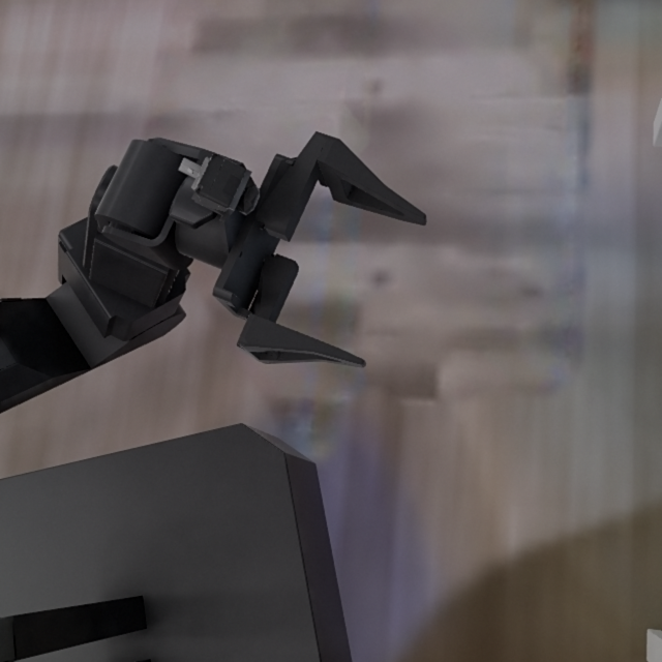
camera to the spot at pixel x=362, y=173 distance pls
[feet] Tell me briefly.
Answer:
About 1.7 ft.
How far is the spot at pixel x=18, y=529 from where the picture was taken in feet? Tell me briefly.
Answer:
The depth is 4.5 ft.
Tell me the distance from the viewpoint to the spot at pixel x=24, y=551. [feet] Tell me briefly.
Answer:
4.5 ft or so.
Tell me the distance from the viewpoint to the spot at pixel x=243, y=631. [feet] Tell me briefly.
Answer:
Close to 4.1 ft.
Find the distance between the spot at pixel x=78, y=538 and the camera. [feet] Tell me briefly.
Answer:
Approximately 4.4 ft.
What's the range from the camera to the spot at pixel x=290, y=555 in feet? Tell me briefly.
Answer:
It's 4.2 ft away.
